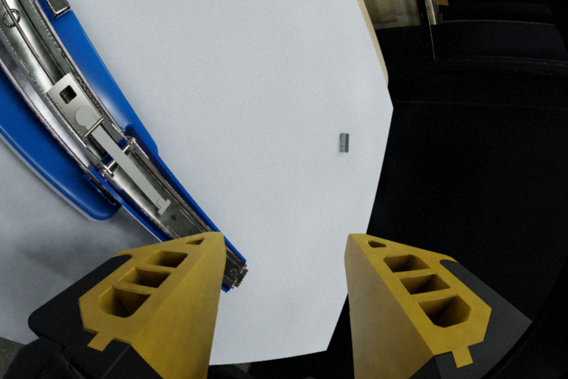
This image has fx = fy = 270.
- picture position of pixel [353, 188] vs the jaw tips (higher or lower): Higher.
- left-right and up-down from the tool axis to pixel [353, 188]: 10.1cm right, then 13.3cm down.
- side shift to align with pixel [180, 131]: 5.9cm left.
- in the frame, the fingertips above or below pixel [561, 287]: Above.
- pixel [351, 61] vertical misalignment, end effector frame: 3.3cm up.
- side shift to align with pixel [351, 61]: 9.0cm right.
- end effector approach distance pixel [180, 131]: 6.5cm.
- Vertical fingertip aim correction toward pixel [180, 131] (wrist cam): Up.
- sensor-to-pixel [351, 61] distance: 34.4cm.
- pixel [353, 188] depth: 37.1cm.
